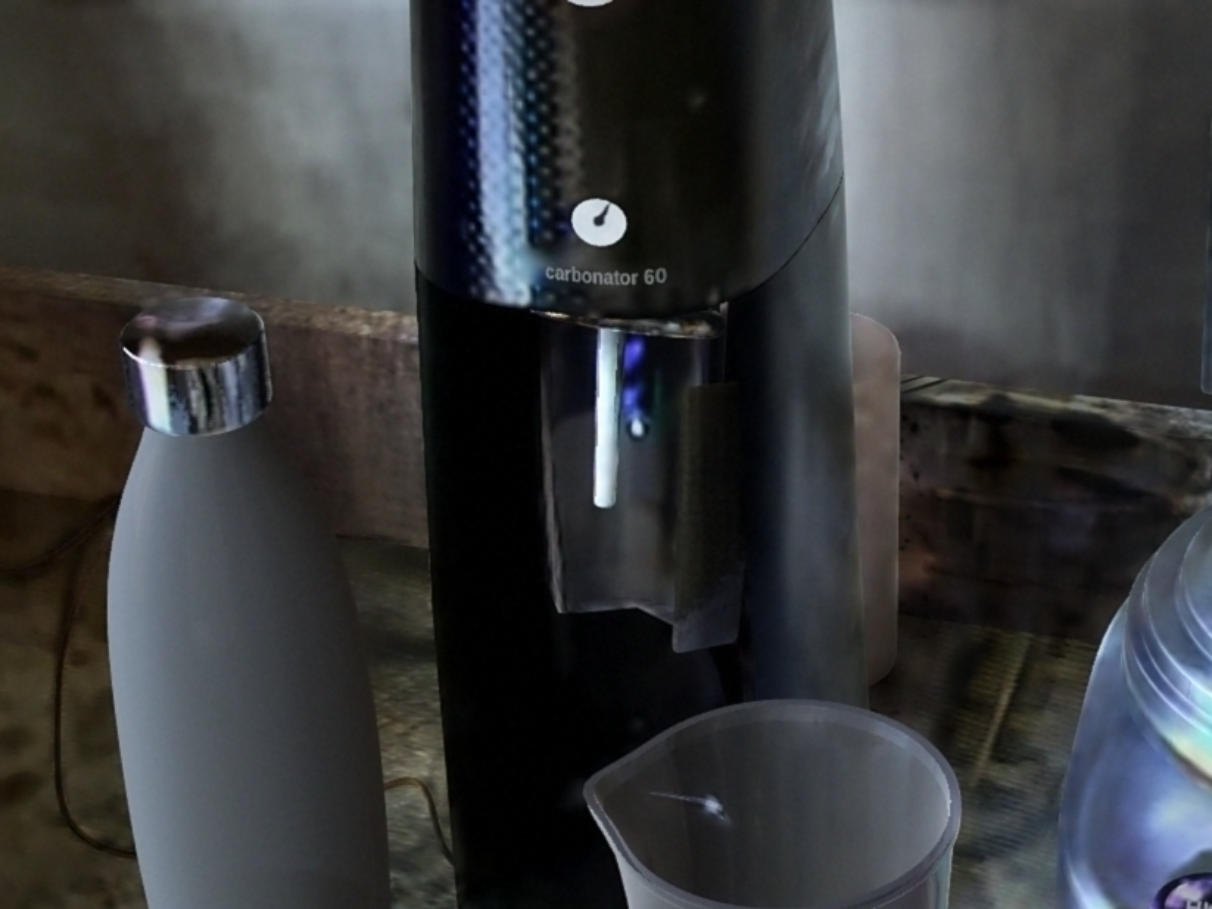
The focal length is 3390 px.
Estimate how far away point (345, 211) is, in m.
1.379
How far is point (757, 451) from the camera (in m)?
1.060
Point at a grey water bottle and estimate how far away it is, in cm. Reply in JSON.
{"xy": [254, 650], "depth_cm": 105.5}
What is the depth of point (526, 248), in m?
1.012
